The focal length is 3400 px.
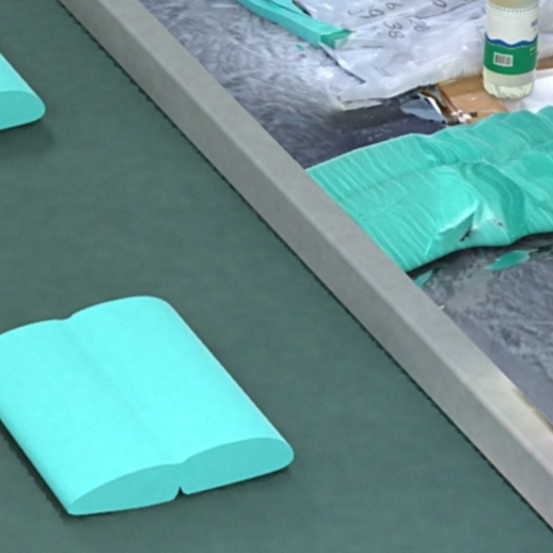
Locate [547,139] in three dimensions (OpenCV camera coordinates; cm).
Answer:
(31.8, -16.1, 400.6)

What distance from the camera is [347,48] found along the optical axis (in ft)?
14.059

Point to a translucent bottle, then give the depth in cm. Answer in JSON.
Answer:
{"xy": [509, 78], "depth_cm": 415.6}

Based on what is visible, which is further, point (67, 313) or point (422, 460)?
point (67, 313)

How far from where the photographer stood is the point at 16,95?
404.7 cm

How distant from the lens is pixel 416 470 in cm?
347.3

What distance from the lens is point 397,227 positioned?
3805mm

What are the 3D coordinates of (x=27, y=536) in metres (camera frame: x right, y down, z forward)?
(-0.245, 0.255, 3.343)

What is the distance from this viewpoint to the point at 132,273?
3.798m

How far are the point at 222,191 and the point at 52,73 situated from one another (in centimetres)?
36.3

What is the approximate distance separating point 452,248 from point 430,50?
0.515m

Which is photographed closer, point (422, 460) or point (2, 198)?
point (422, 460)

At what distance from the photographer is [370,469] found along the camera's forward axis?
3.472 m

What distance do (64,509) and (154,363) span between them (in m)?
0.209

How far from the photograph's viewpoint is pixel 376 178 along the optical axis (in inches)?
153.99

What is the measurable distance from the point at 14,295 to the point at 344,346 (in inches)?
14.65

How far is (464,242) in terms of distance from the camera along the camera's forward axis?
384.0cm
